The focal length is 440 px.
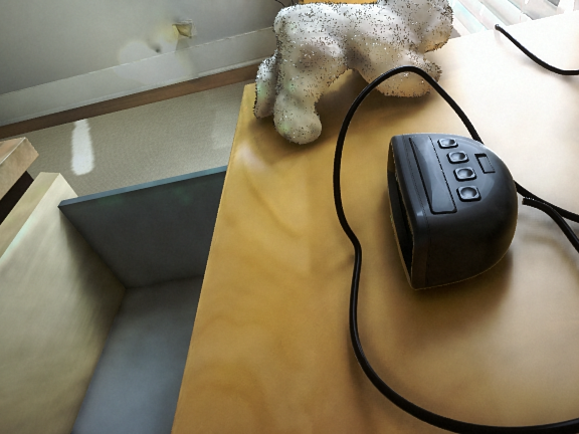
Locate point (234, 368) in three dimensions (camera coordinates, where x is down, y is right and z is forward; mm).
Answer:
(75, -27, 224)

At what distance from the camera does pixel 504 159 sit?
28.4 centimetres

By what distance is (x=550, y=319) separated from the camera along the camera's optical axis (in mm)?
196

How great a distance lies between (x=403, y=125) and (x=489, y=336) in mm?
194

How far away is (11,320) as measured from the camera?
1.479 feet

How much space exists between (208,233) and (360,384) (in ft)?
1.293

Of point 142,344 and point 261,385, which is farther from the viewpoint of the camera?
point 142,344

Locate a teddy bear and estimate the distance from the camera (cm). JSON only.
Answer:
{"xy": [299, 53], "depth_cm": 34.0}

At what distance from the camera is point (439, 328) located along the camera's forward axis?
208mm

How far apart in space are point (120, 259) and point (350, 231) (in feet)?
1.429

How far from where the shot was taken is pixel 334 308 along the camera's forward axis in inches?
9.19

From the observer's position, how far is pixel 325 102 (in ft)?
1.327

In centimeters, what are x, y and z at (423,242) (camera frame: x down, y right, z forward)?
(1.2, 6.3, 20.4)

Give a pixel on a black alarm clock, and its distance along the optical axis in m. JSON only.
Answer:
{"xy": [472, 214], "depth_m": 0.206}

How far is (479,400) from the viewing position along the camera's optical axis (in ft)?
0.588

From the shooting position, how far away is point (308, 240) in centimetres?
27.7

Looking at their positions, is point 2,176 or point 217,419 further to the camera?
point 2,176

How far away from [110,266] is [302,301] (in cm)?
44.2

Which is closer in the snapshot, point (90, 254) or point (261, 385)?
point (261, 385)
